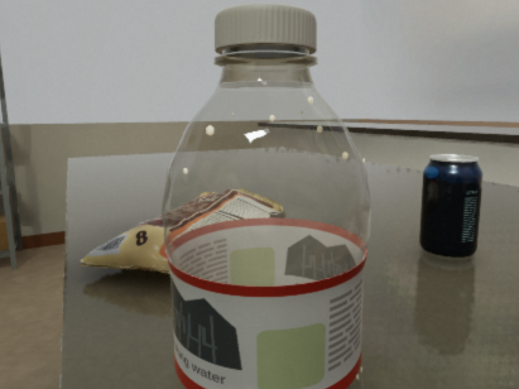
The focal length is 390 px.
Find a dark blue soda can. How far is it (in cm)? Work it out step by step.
Pixel: (459, 200)
Endpoints: (446, 260), (454, 155)
Size in the image = √((454 - 446)² + (260 - 155)²) = 105 px
Actual size ≈ 12.5 cm
Distance = focal length × actual size / size in the image = 390 × 12.5 / 105 = 46.4 cm
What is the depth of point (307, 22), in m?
0.105
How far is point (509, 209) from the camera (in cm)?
71.6
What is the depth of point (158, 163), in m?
1.381
